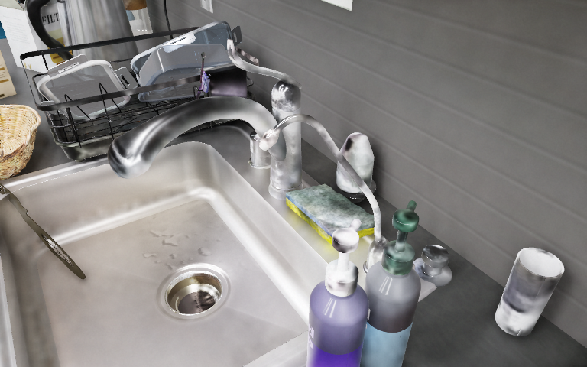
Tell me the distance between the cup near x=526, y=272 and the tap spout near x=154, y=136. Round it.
16 inches

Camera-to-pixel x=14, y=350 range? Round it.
19 inches

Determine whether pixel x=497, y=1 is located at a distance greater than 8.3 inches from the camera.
Yes

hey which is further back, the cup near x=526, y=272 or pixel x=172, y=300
Pixel x=172, y=300

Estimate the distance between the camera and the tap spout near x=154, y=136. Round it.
19 inches

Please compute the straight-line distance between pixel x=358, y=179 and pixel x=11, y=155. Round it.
22 inches

